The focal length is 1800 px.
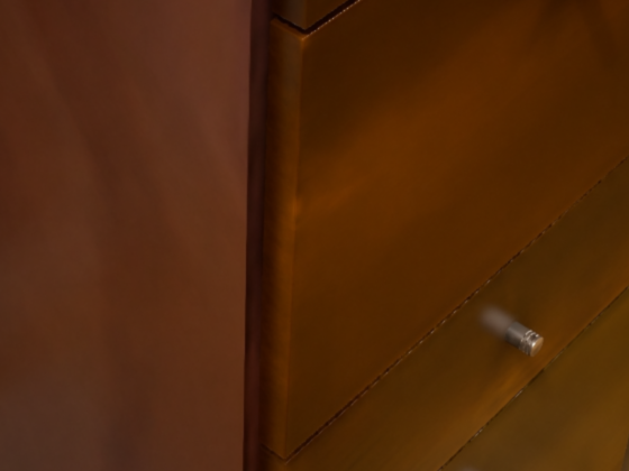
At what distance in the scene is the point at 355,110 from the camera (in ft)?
2.17

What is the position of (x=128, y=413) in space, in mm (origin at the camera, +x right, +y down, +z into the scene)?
(-84, 81, 817)

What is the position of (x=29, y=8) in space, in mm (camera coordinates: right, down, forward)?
(-110, -88, 693)

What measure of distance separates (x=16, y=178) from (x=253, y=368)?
0.443ft

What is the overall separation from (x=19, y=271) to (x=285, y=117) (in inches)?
8.87

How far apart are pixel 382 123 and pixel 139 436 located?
0.723 feet

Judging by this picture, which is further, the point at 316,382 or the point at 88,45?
the point at 316,382

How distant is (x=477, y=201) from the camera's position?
791 millimetres

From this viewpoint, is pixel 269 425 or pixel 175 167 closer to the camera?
pixel 175 167

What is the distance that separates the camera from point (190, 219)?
2.285 ft

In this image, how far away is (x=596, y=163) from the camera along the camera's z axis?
882 millimetres

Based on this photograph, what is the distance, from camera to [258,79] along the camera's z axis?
62.9 cm

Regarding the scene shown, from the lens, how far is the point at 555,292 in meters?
0.93

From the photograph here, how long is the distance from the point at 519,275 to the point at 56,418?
0.771 feet

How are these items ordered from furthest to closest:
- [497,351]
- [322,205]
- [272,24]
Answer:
[497,351] > [322,205] > [272,24]

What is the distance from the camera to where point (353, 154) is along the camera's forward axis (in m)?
0.68

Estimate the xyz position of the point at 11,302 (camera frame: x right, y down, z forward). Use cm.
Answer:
(-14.1, 3.1, 83.7)

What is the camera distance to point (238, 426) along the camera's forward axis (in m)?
0.76

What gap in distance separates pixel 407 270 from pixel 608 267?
0.783ft

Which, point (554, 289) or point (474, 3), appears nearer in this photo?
point (474, 3)

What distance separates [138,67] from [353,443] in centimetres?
23.1

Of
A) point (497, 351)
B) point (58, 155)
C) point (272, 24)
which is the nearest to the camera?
point (272, 24)

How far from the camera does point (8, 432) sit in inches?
36.14
